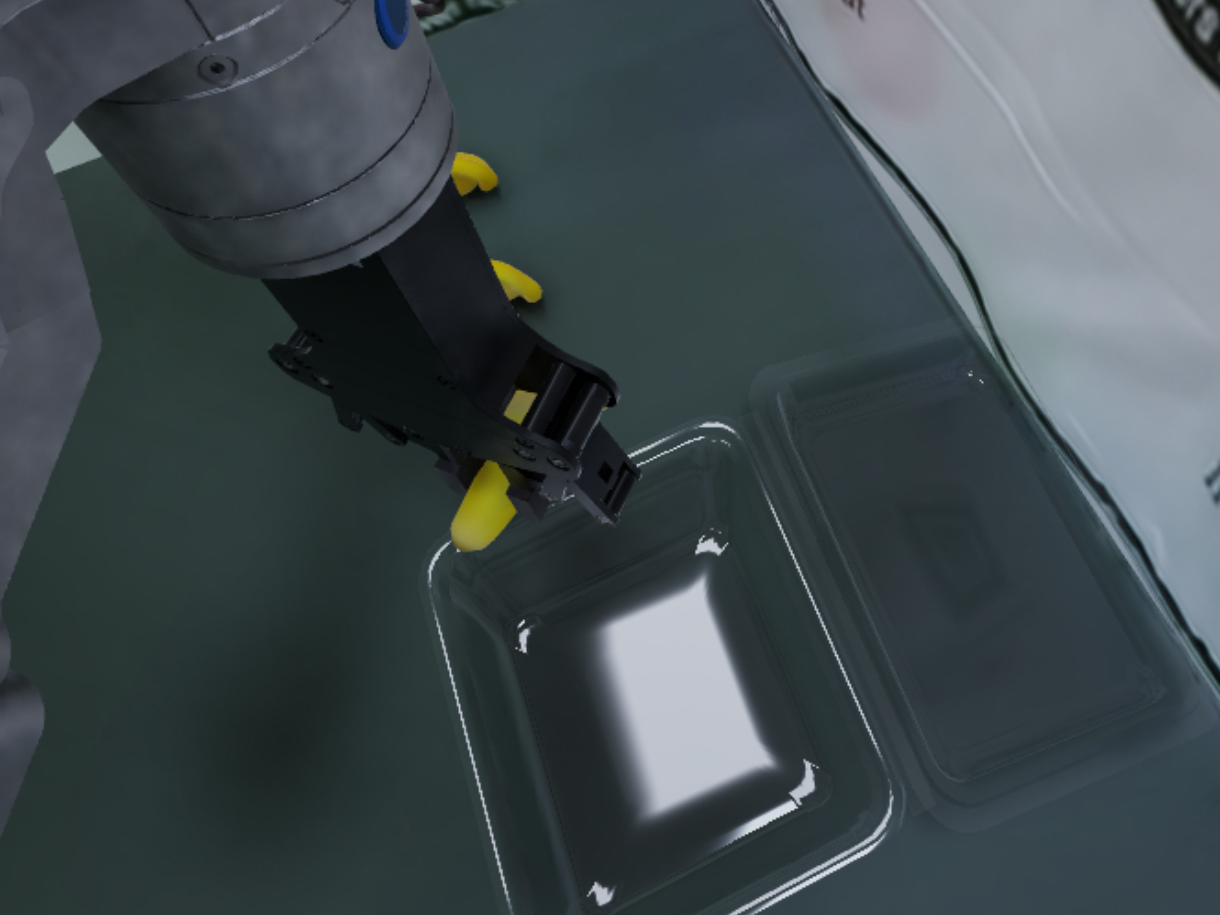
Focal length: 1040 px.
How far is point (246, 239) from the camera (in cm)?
17.3
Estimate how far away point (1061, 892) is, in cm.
33.9
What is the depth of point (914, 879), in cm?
34.3
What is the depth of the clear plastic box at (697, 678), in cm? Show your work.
Physical size ≈ 23.7 cm
Endpoints: (467, 782), (1107, 495)
Apparent size = √((1107 − 467)² + (782 − 495)²) = 701 px
Distance from the camera = focal length × physical size ÷ apparent size = 1040 × 23.7 ÷ 701 = 35.2 cm
